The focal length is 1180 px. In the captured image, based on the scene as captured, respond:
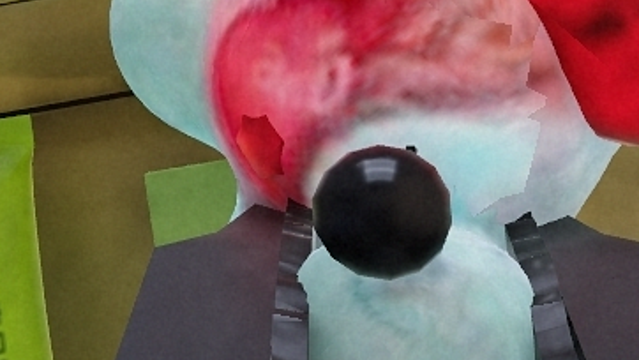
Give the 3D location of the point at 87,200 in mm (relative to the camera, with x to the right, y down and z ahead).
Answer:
(-44, 4, 225)

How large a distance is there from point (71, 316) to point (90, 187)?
0.025 meters

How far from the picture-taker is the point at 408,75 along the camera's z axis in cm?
10.1

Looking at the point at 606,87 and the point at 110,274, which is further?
the point at 110,274

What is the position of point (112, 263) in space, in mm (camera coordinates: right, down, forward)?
(-39, 16, 224)

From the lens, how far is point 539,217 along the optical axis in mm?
110

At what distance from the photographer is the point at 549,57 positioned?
0.104 m

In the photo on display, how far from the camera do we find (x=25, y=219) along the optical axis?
0.597ft

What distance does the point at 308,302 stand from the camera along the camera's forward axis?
92 mm

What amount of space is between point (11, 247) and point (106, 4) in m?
0.039

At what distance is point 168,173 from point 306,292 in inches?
4.41

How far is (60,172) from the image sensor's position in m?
0.226

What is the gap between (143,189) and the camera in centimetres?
22.5

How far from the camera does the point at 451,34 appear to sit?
0.101m

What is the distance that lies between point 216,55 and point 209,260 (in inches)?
0.97
